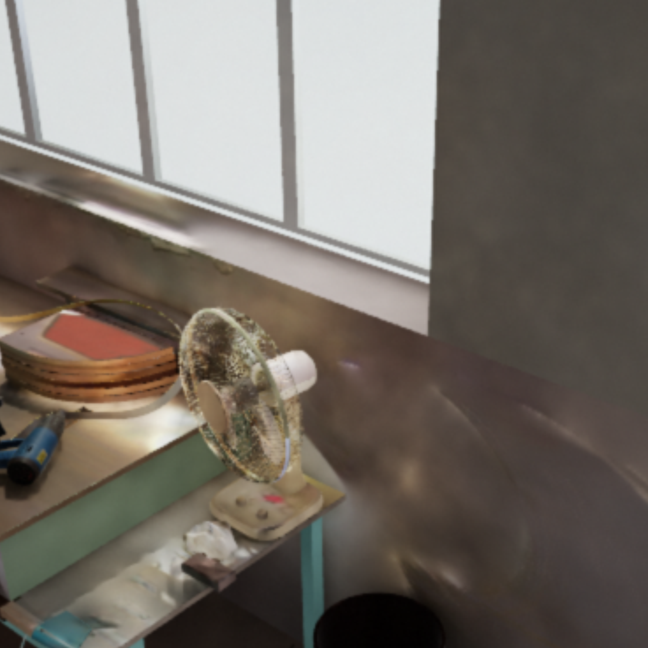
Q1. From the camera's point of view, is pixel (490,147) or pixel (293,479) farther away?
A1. Pixel (293,479).

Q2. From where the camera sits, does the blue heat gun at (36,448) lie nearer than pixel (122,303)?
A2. Yep.

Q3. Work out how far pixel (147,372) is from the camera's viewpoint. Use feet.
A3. About 9.6 ft.

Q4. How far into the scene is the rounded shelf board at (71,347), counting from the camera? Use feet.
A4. About 9.7 ft.

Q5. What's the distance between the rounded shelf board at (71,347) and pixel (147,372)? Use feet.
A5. About 0.7 ft.

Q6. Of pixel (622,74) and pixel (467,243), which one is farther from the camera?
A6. Pixel (467,243).

